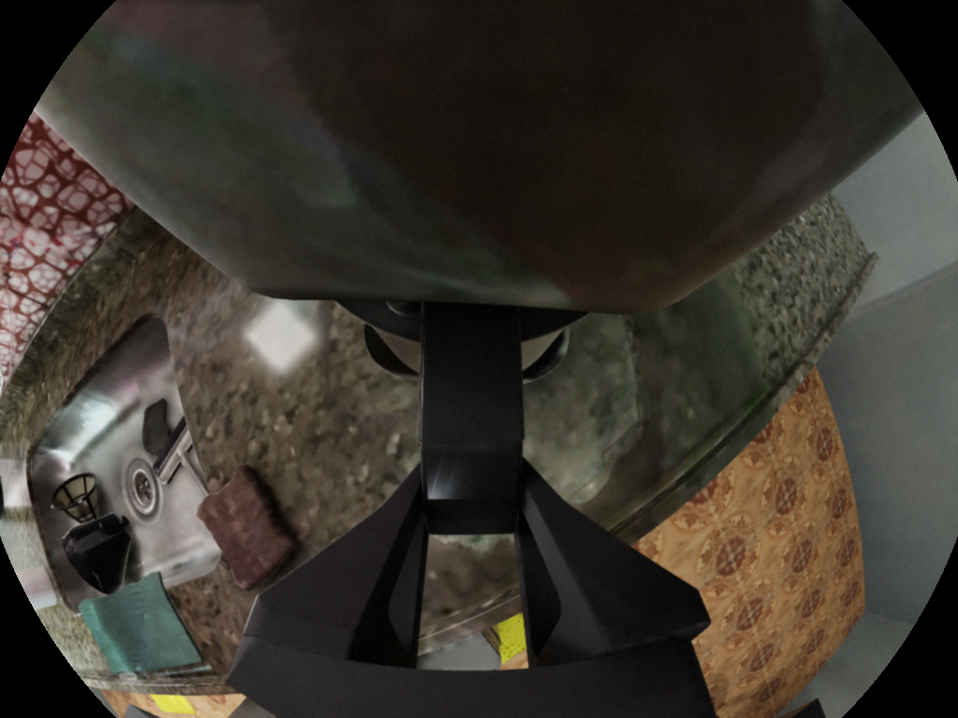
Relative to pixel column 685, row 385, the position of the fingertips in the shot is lower.
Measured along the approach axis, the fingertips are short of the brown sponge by 7.2 cm.
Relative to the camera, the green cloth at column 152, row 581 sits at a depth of 21.6 cm.
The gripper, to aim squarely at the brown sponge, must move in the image down.
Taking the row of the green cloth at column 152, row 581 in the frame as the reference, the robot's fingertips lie above it.
